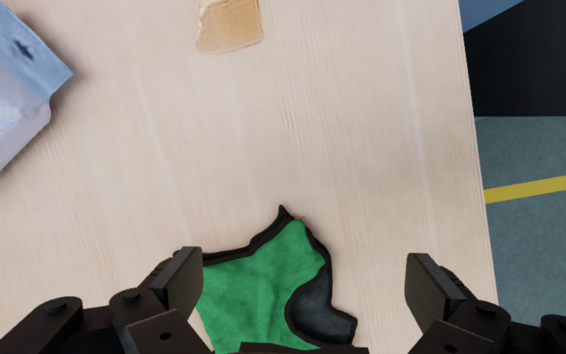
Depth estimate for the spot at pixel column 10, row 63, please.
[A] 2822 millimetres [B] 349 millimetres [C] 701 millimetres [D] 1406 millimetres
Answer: [B]
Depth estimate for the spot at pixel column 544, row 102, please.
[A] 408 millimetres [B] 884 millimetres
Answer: [A]
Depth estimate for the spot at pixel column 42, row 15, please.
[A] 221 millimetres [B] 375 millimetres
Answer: [B]
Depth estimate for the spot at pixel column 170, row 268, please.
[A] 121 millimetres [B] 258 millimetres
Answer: [A]
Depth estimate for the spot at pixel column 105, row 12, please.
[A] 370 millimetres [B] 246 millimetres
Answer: [A]
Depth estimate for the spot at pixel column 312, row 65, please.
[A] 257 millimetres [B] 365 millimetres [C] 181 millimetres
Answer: [B]
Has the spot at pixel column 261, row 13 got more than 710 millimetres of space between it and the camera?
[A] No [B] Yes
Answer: [A]
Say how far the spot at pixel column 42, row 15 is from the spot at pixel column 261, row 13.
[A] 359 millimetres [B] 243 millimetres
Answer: [B]
